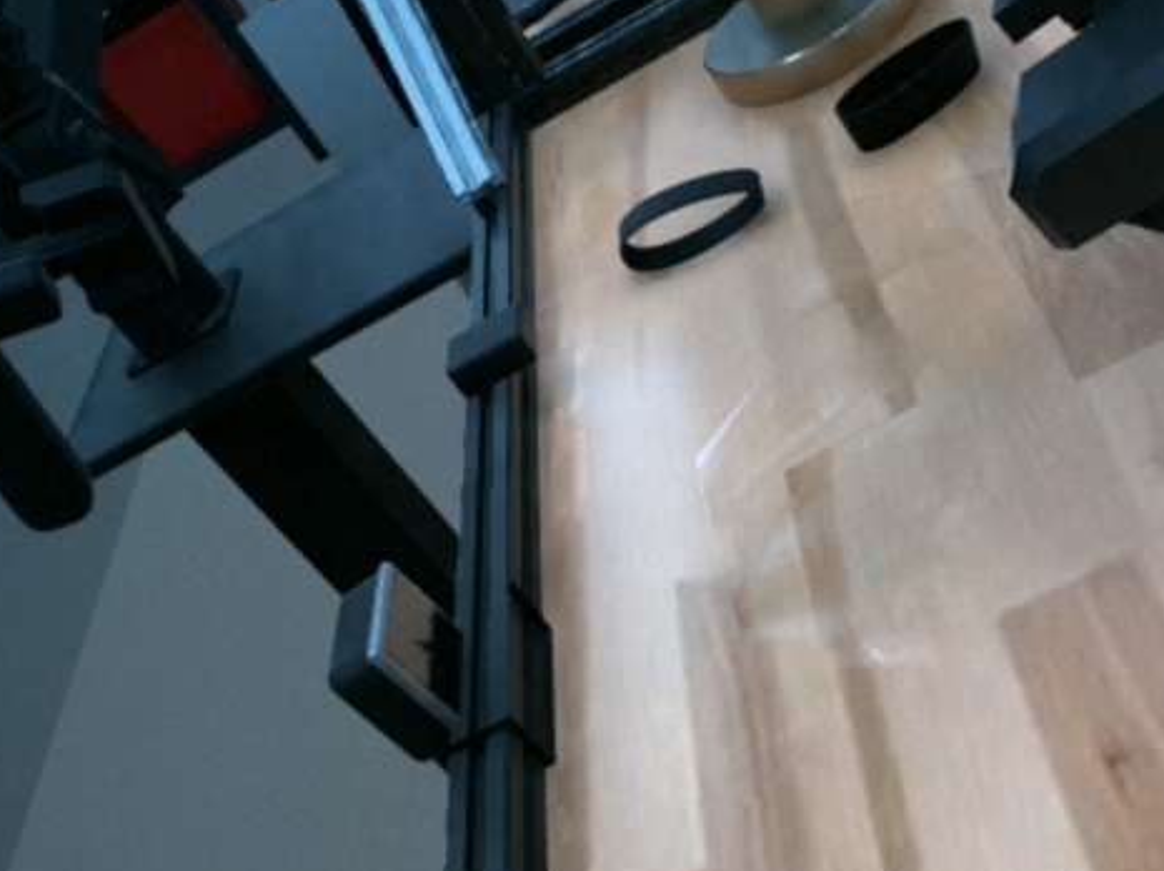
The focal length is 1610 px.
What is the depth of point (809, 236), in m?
0.594
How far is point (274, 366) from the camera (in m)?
0.785
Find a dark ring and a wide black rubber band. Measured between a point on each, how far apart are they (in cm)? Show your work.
Dark ring: at (872, 98), depth ≈ 62.7 cm
Wide black rubber band: at (672, 254), depth ≈ 63.3 cm
Gap in the image plane ≈ 9.9 cm
Depth gap = 63.3 - 62.7 = 0.6 cm
Straight-line distance = sqrt(gap in the image plane^2 + depth gap^2) = sqrt(9.9^2 + 0.6^2) = 9.9 cm
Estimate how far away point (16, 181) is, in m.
0.761
